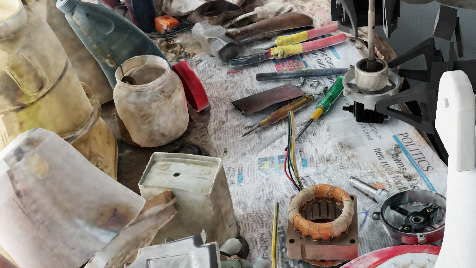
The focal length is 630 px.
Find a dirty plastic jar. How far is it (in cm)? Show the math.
Pixel: (164, 119)
Opposite edges: (139, 55), (158, 146)
Apparent span = sqrt((158 - 139)^2 + (146 - 55)^2) = 93 px
Physical span: about 12.8 cm
Distance = focal length * physical span / apparent span = 630 * 12.8 / 93 = 86.7 cm
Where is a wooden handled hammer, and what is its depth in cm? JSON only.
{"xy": [220, 40], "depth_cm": 104.1}
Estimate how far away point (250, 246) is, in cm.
71.0
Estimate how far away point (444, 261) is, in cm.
42.7
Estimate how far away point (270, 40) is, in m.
1.108
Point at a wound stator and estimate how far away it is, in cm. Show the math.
Pixel: (309, 238)
Opposite edges: (322, 184), (322, 266)
Apparent span = 266 - 184 = 82 px
Physical span: about 8.6 cm
Distance = focal length * physical span / apparent span = 630 * 8.6 / 82 = 66.1 cm
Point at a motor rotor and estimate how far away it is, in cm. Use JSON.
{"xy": [376, 76], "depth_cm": 84.1}
